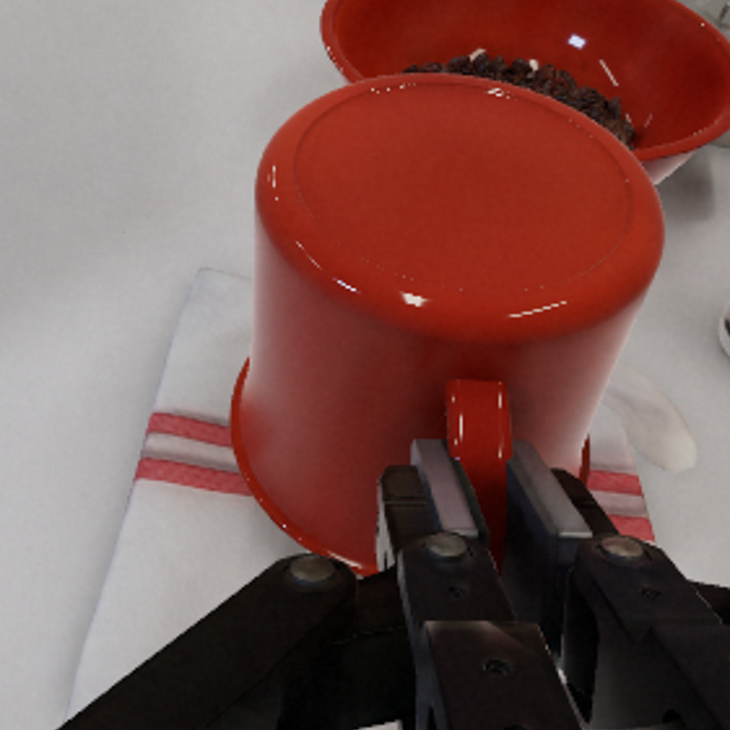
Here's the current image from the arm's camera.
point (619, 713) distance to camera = 11.1 cm
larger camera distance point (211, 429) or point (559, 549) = point (211, 429)
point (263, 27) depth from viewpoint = 44.1 cm
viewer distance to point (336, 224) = 16.2 cm
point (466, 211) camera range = 16.8 cm
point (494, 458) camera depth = 15.5 cm
